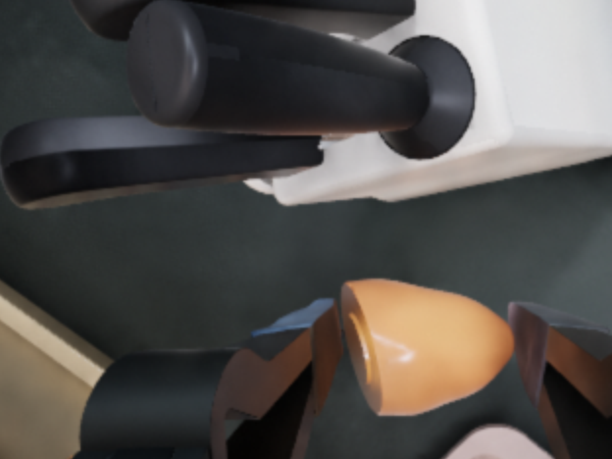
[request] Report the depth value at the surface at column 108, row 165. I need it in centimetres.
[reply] 8.4 cm
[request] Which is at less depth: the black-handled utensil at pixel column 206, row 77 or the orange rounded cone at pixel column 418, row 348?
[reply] the black-handled utensil
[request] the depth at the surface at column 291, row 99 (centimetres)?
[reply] 6.2 cm
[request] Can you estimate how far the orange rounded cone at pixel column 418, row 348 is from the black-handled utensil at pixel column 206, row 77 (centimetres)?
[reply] 9.1 cm
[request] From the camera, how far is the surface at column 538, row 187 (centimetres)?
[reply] 20.5 cm
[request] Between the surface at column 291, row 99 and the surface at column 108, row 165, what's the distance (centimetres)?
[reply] 3.6 cm
